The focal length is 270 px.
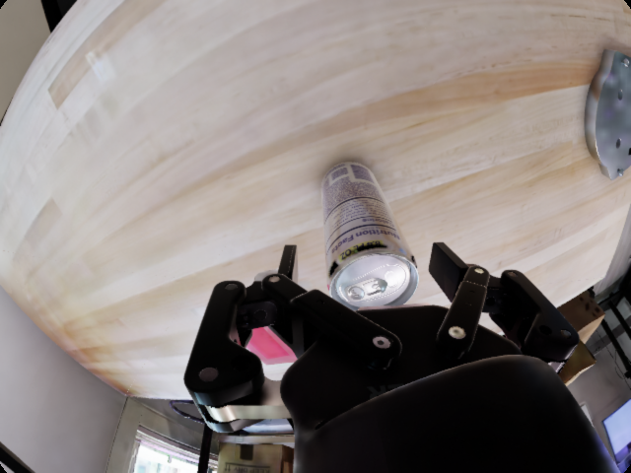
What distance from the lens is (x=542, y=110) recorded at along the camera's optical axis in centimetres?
19.4

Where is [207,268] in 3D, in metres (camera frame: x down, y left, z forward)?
(0.040, 0.134, 0.313)

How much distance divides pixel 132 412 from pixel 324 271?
0.997 m

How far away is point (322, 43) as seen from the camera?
0.178 m

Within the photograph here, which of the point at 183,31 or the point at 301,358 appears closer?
the point at 301,358

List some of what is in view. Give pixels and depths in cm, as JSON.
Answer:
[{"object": "soda can", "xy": [377, 274], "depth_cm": 13.9}]

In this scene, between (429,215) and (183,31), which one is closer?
(183,31)

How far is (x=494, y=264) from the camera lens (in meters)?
0.316

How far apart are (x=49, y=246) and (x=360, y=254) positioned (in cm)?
49.9

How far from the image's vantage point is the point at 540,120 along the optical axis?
0.658 feet

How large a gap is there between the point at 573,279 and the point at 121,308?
2.785 ft

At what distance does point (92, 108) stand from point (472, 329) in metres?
0.350

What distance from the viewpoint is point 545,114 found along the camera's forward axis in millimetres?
196

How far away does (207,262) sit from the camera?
1.008ft

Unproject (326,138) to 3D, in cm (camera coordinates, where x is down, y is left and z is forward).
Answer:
(-8.7, -1.0, 22.6)

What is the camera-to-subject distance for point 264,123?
0.217 m

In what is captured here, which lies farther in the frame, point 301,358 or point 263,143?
point 263,143

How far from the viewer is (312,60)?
0.612 feet
